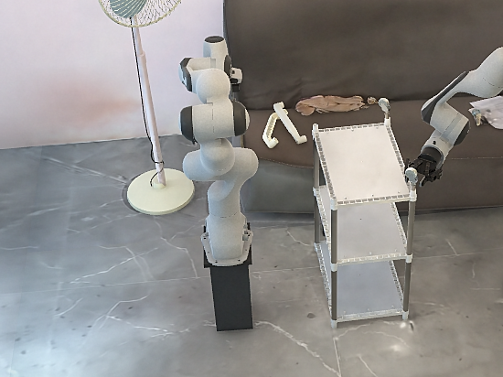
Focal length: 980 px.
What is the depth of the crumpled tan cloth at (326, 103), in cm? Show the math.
Actual span ≈ 31.2 cm
Opposite edges: (295, 107), (363, 100)
Apparent span = sqrt((363 - 295)^2 + (107 - 100)^2) = 68 px
Distance from the camera = focal length * actual span / apparent span = 980 * 31.2 / 68 = 449.6 cm
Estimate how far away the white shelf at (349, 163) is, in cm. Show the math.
Actual span ≈ 29.3 cm
Opposite edges: (322, 167), (401, 158)
Apparent span = sqrt((401 - 322)^2 + (167 - 158)^2) = 80 px
Distance from the camera = focal length * actual span / apparent span = 980 * 29.3 / 80 = 358.9 cm
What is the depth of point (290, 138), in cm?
417.6
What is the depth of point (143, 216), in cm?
432.3
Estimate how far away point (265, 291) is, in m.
3.946
